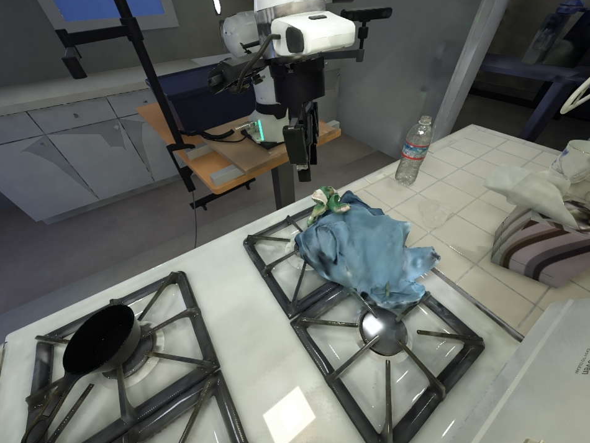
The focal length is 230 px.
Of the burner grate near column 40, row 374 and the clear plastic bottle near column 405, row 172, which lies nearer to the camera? burner grate
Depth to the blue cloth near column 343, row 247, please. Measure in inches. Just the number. 17.8
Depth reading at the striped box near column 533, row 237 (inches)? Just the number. 16.4
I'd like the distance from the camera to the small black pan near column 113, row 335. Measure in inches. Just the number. 15.6
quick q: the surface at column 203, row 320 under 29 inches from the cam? yes
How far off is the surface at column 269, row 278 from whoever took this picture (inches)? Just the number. 19.3
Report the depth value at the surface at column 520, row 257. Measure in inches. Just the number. 17.8
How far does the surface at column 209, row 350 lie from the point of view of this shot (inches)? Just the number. 15.6
